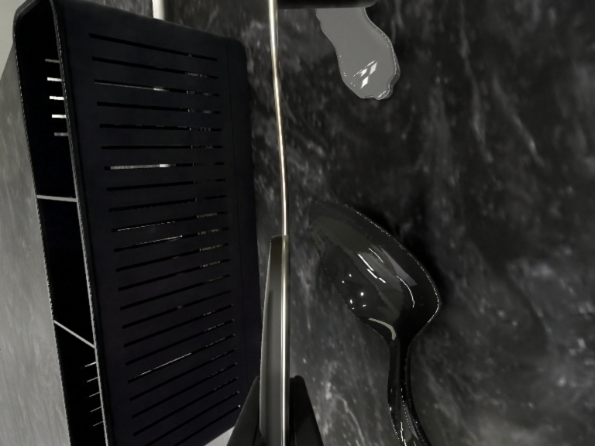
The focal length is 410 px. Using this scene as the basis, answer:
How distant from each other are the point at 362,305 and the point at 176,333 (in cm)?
10.6

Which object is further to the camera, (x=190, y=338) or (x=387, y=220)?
(x=190, y=338)

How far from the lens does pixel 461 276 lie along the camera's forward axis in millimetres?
183

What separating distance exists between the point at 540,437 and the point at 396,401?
0.058 metres

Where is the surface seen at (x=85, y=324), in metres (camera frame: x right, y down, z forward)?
(-0.118, 0.056, 0.229)

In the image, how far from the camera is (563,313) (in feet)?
0.516

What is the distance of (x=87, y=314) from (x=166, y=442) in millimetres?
86

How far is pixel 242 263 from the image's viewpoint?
267mm

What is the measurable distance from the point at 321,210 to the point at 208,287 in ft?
0.319

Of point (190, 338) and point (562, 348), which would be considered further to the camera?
point (190, 338)

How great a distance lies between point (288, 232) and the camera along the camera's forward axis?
80mm

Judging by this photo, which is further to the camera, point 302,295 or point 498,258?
point 302,295

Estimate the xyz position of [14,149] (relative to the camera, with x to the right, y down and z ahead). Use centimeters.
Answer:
(-45.7, -11.9, 66.6)

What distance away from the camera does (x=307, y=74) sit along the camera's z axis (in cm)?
22.7

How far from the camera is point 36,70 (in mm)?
222

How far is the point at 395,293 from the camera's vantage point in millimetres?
206

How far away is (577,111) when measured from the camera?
0.478 ft
